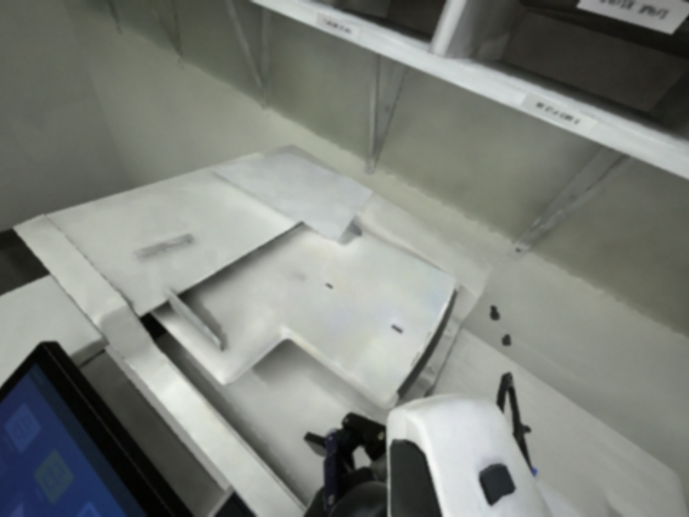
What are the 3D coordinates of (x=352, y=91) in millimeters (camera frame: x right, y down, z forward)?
(16, -402, 651)

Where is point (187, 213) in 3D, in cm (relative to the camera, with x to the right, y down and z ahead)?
(-23.3, -6.7, 39.8)

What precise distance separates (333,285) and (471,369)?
1.016 feet

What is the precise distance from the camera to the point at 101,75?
1.319 m

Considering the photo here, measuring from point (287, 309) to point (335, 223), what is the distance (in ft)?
0.559

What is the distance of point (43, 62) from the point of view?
1.242 m

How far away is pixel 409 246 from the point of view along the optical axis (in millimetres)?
468

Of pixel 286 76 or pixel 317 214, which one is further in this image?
pixel 286 76

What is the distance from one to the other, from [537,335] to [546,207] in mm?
339

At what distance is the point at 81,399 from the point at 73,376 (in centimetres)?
3.0

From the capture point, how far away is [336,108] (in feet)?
2.286

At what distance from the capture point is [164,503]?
0.255m

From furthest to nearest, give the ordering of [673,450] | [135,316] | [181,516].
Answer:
1. [673,450]
2. [135,316]
3. [181,516]

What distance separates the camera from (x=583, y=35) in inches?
15.97

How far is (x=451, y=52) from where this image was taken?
0.885 ft

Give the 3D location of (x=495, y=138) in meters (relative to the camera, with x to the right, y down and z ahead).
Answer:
(0.296, -0.236, 0.535)

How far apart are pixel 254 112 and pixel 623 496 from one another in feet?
3.848

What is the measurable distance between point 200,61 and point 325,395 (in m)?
1.084

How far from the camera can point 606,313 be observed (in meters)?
0.575

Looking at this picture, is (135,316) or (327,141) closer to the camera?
(135,316)

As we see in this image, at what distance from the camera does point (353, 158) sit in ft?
2.428

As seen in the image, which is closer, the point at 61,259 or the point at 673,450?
the point at 61,259

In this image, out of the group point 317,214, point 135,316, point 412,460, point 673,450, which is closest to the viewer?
point 412,460
